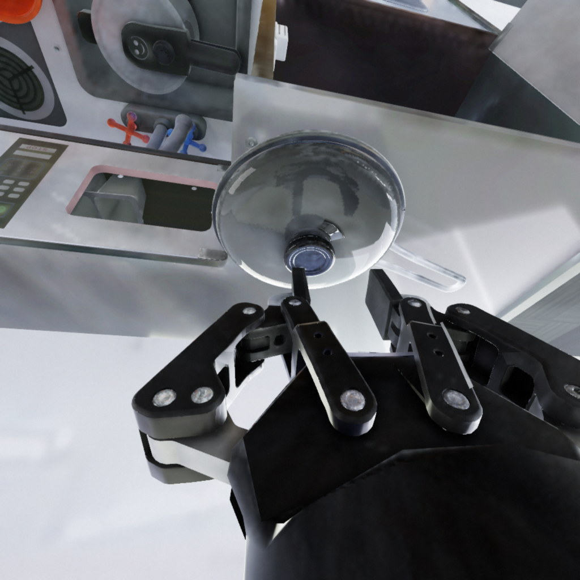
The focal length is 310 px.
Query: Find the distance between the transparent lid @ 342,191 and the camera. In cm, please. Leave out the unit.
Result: 16
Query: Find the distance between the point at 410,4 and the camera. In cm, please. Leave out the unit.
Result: 39
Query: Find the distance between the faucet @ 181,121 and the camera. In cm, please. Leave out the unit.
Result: 42
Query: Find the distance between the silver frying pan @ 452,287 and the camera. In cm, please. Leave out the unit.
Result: 26
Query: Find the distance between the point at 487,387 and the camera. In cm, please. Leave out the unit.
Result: 11
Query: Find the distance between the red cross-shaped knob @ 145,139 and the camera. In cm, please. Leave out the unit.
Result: 49
